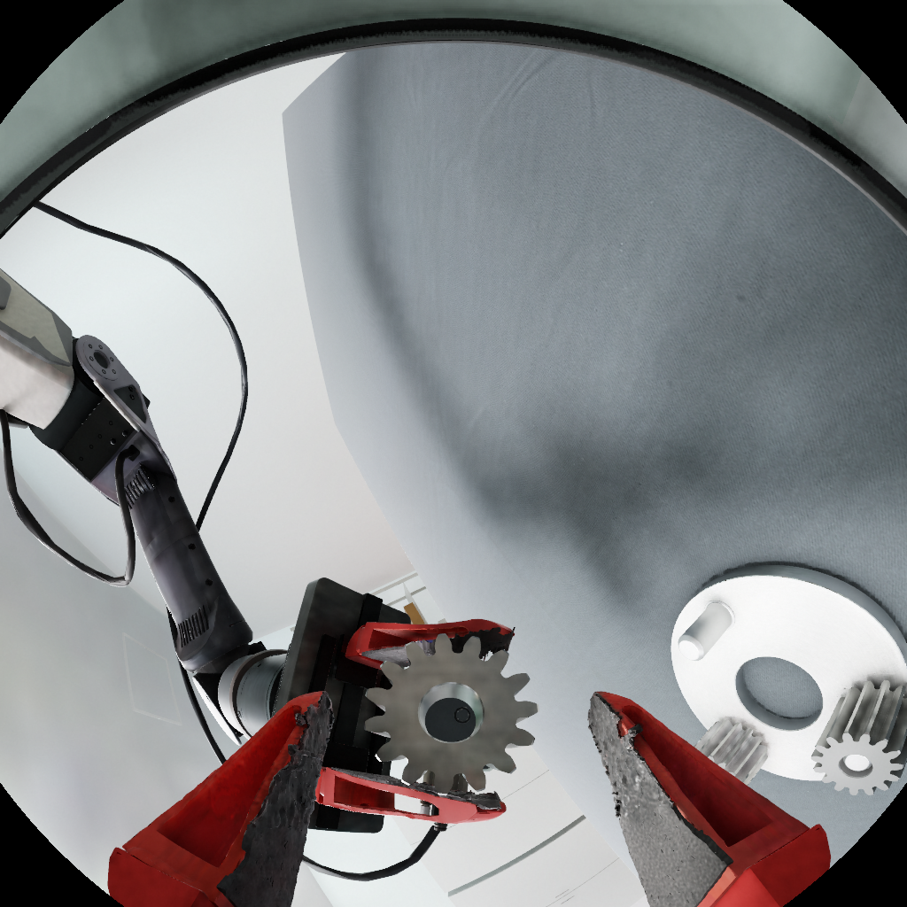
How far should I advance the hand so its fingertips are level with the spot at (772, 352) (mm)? 12 millimeters
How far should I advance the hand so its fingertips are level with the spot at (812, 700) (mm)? 16 millimeters
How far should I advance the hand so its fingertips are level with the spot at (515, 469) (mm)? 194 millimeters
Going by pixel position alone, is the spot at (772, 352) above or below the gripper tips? Above
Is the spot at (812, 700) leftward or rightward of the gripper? Right
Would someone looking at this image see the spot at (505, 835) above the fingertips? No
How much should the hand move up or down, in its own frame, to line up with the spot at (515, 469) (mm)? 58 millimeters up
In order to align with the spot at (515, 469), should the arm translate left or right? Right
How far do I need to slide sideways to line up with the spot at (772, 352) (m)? 0.099 meters right
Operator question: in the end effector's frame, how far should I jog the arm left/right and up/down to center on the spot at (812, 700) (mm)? 158 millimeters right, 45 millimeters down
